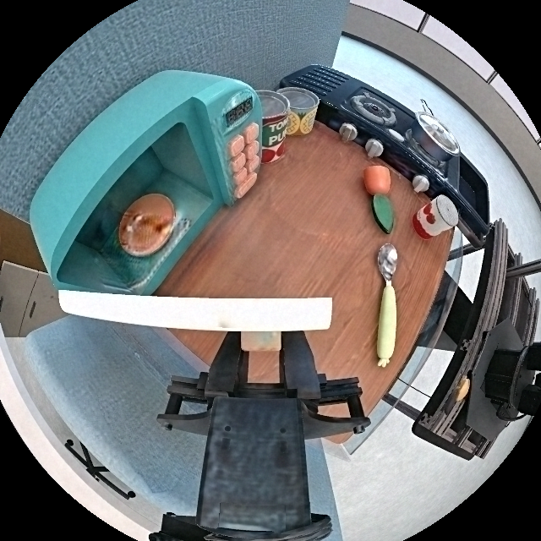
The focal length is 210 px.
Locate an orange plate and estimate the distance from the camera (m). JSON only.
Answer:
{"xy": [156, 218], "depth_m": 0.206}

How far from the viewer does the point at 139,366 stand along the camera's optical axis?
0.257m

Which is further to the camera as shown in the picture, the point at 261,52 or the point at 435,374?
the point at 435,374

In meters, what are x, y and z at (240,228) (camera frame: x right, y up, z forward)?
(-0.035, 0.049, 0.238)

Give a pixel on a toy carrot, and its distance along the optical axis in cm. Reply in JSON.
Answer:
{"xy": [377, 181], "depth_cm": 22.6}

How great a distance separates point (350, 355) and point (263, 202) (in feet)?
0.691

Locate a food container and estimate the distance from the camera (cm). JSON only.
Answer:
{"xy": [425, 217], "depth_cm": 21.9}

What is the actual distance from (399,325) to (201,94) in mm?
306

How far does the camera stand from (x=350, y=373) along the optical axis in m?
0.210

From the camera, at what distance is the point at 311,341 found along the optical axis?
0.216 metres

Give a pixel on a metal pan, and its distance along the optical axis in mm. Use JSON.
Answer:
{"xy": [433, 150], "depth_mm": 208}

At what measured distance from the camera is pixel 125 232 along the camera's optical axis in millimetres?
202

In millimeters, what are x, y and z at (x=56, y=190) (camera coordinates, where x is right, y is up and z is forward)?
(-146, 55, 79)

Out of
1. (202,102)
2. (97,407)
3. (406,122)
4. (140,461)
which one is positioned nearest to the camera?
(202,102)

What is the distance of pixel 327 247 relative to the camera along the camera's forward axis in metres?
0.238

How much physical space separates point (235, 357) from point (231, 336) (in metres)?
0.017

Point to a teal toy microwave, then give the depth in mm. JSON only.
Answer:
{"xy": [212, 133], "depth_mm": 124}

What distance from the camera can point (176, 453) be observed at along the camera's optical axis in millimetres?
161

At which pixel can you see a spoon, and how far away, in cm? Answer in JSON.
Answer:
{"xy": [386, 327], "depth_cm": 20.6}

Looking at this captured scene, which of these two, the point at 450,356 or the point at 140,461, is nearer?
the point at 140,461

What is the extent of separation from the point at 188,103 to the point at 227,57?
0.563 ft

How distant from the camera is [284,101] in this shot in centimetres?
19.1

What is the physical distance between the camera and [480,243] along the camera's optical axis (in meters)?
0.218
